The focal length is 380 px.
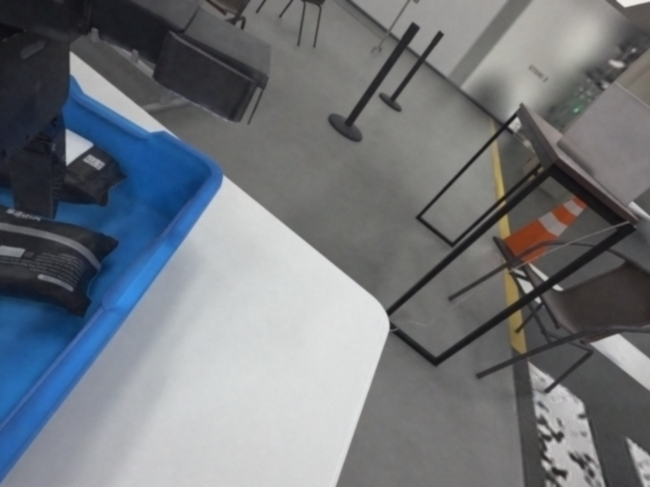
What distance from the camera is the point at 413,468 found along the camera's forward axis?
1.286 meters

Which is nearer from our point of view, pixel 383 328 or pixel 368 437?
pixel 383 328

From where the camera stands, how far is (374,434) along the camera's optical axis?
1294mm

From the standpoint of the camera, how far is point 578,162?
1335mm

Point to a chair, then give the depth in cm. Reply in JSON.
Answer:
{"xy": [611, 327], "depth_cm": 154.1}

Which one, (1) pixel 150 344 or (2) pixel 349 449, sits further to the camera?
(2) pixel 349 449

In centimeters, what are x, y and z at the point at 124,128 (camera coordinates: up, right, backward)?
(10.9, -19.0, -36.2)

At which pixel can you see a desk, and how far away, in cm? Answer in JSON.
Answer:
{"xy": [571, 181], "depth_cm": 119.1}

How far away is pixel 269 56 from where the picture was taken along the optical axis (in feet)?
0.609

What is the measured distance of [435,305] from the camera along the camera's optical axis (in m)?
2.046

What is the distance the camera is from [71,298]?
0.906 ft

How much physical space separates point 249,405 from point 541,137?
1.511 meters

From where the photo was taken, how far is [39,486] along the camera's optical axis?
0.220 m

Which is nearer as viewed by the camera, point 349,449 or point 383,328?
point 383,328

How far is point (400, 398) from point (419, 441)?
157mm

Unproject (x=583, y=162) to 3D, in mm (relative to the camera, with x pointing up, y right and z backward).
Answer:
(280, 893, -1322)

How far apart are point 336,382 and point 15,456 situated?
0.880 ft

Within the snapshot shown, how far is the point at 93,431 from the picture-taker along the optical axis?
0.251 m

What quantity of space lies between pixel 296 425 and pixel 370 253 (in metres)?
1.732
